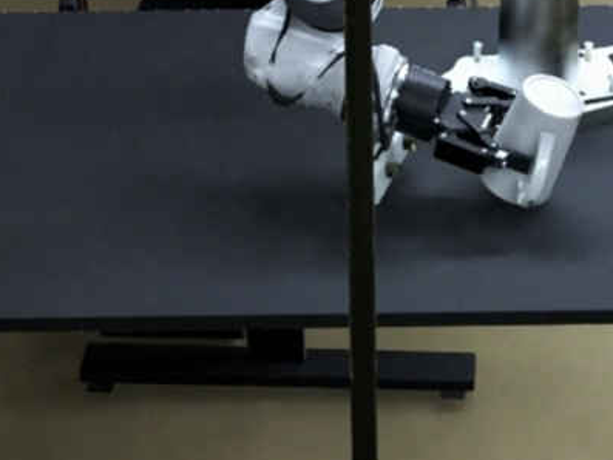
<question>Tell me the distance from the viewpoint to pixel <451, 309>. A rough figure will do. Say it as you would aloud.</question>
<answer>Three hundred nine centimetres.</answer>
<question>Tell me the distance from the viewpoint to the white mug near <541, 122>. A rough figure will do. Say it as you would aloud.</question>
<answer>Three hundred sixteen centimetres.</answer>
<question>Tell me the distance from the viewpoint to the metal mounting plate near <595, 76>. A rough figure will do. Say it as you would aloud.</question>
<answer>Three hundred forty-seven centimetres.</answer>
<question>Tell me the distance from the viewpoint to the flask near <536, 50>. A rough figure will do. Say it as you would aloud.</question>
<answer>Three hundred thirty-eight centimetres.</answer>
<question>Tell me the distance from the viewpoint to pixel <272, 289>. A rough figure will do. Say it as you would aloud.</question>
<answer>Three hundred fourteen centimetres.</answer>
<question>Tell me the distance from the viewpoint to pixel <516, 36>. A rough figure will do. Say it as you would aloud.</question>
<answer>Three hundred thirty-eight centimetres.</answer>
